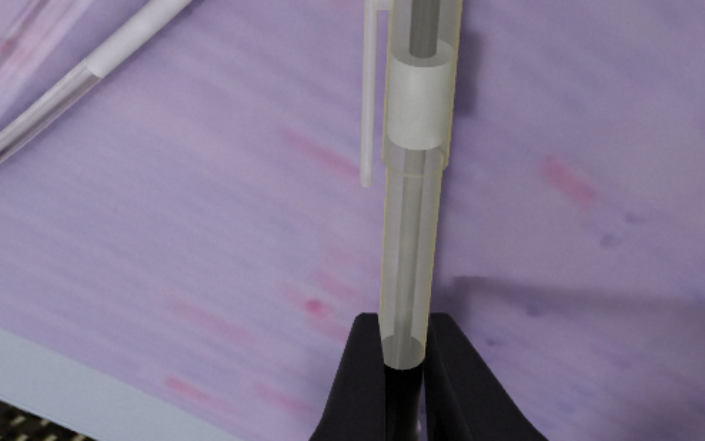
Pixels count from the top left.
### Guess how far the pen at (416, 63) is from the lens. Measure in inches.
4.1

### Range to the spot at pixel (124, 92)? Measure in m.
0.133

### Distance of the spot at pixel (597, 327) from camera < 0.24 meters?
yes

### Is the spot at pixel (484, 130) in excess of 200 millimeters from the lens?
no

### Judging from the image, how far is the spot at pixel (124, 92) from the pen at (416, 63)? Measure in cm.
5.0

